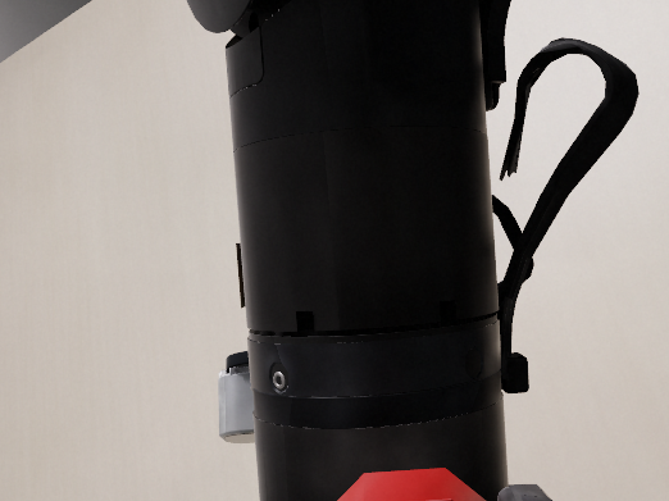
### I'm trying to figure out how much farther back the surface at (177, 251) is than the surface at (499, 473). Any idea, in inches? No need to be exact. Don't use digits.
Eighteen inches.

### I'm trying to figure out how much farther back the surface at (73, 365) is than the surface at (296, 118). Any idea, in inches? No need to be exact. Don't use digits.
Nineteen inches.

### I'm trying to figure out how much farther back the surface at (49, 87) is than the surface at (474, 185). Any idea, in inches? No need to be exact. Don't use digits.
Twenty-four inches.

